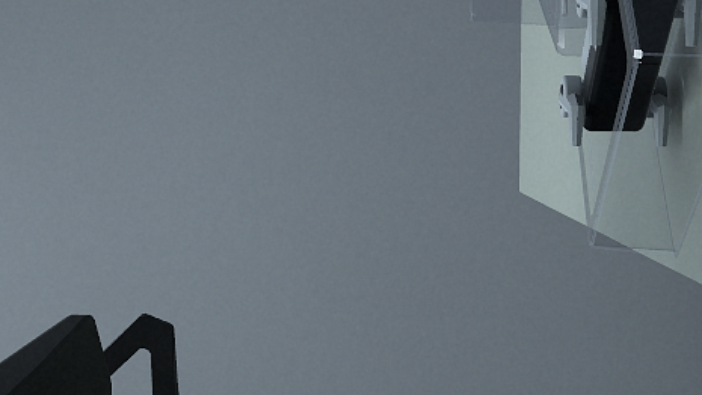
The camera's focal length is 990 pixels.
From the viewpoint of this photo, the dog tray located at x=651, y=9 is 45.0 centimetres away.
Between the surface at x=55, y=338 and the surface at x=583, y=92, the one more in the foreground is the surface at x=55, y=338.
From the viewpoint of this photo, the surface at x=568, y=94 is 56.7 centimetres away.
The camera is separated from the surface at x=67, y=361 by 11.9 centimetres.
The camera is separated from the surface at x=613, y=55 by 52.2 centimetres.
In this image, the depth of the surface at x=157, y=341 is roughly 43.0 centimetres.
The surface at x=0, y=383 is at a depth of 10.7 centimetres.
